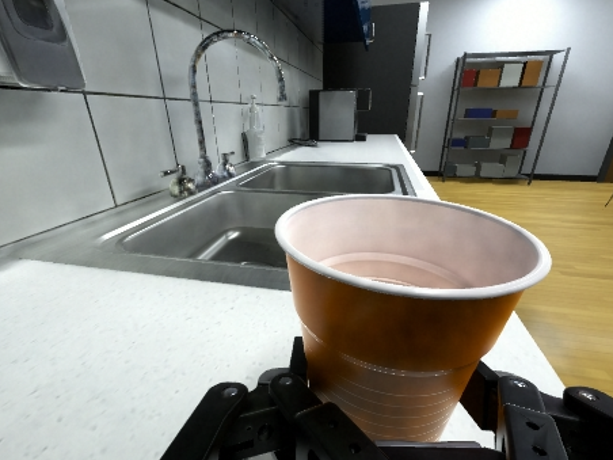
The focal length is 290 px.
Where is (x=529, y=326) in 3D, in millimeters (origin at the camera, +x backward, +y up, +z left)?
(-1450, -497, -1148)

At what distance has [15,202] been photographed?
16.35 inches

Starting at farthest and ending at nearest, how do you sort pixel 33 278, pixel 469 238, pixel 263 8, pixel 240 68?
pixel 263 8 > pixel 240 68 > pixel 33 278 > pixel 469 238

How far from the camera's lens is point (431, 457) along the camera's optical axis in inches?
2.82

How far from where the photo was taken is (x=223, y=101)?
3.049ft

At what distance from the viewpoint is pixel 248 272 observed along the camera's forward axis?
325mm

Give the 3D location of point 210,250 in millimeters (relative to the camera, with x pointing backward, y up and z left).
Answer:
(-658, -47, 216)

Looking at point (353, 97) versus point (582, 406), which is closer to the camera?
point (582, 406)

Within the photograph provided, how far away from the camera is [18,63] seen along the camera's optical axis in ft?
1.055

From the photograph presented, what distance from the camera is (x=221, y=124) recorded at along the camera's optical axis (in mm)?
931

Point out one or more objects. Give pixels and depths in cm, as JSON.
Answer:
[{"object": "wall dispenser", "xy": [38, 45], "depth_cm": 33.6}, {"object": "orange plastic cup", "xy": [422, 284], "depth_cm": 14.8}, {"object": "tap spout", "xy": [229, 33], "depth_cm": 63.9}, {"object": "soap bottle", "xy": [256, 130], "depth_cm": 105.6}]

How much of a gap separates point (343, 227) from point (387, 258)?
30 mm

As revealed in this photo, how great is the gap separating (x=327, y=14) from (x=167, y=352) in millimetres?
1747

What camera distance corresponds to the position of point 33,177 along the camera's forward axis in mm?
435

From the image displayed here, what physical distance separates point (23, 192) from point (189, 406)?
1.463 feet

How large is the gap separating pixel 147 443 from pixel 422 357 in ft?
0.546

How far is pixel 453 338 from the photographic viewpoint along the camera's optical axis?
0.252 feet

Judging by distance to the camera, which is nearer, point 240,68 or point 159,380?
point 159,380
